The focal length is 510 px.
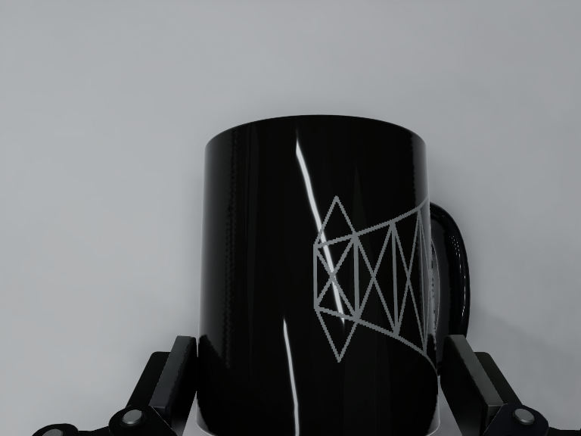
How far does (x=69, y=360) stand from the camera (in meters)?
0.209

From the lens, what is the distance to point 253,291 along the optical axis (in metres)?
0.149

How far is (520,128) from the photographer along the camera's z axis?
0.842 feet

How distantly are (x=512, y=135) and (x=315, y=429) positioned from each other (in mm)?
185

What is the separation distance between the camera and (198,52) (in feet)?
0.783

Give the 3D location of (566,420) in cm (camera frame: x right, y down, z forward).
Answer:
(12.7, 9.3, 23.5)

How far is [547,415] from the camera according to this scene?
0.234 metres

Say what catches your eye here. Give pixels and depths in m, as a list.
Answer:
- black mug (305, 290): 0.145 m

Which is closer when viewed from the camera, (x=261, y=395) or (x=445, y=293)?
(x=261, y=395)

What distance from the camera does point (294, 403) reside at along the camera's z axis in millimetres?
140

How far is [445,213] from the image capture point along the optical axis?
221mm

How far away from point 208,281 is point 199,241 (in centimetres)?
6.1

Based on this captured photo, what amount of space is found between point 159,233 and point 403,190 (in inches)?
4.44

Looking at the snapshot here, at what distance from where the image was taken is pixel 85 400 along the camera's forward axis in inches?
8.14

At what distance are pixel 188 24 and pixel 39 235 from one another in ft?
0.383

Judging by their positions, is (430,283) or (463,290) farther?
(463,290)

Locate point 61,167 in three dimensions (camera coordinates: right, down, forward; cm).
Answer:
(-9.9, -2.2, 22.1)

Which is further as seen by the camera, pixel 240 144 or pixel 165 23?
pixel 165 23
